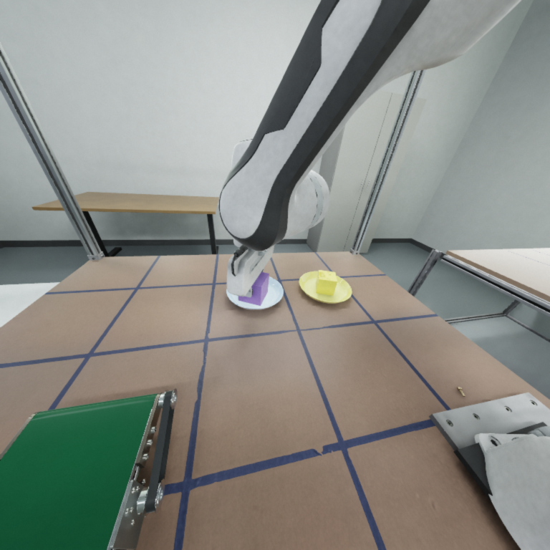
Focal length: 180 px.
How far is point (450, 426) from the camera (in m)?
0.322
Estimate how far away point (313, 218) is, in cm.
26.6
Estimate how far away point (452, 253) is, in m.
1.066
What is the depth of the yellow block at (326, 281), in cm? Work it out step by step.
Real size ≈ 8.1 cm
Edges: (324, 294), (328, 271)
Apparent size = √((328 − 324)² + (294 − 271)²) = 23 px
Distance from the camera = focal length × real size ÷ apparent size = 180 × 8.1 ÷ 23 = 63.4 cm
